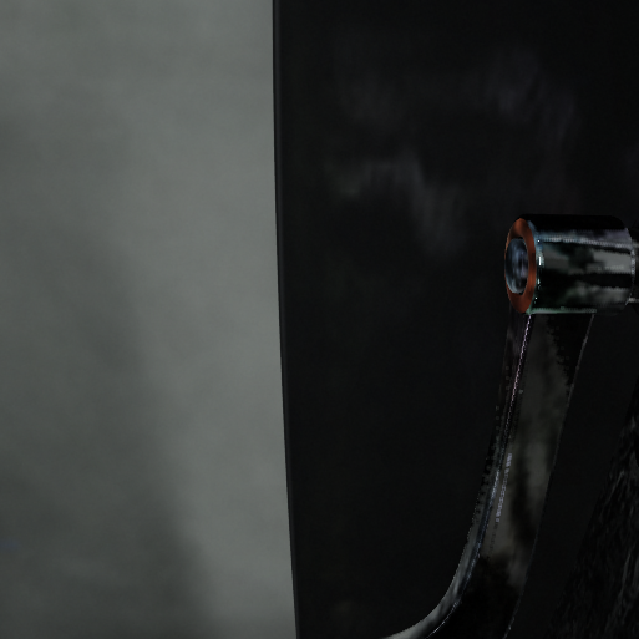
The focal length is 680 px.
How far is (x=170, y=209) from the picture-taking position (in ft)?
0.550

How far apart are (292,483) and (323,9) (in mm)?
130

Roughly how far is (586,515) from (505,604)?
11.5cm

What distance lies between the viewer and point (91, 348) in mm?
188

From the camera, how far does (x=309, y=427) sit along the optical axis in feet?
0.603

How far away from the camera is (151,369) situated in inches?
7.58

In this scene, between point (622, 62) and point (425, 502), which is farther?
point (425, 502)

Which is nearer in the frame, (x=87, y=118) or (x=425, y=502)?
(x=87, y=118)

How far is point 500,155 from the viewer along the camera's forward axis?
146 millimetres

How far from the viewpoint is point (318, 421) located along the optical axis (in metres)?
0.183

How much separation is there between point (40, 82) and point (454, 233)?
107 millimetres

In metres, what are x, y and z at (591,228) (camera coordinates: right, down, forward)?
(0.038, -0.013, 0.089)

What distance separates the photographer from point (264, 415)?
0.664ft

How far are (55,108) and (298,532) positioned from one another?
14.2cm

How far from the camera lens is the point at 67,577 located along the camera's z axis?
0.243 meters

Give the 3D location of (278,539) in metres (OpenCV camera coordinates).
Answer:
(-0.015, 0.078, 0.232)
